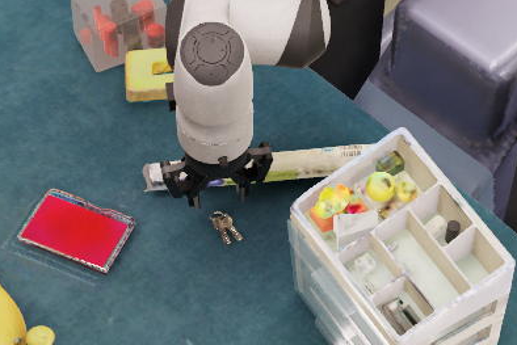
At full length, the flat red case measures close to 0.4 feet.
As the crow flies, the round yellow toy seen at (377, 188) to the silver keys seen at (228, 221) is 1.0 feet.
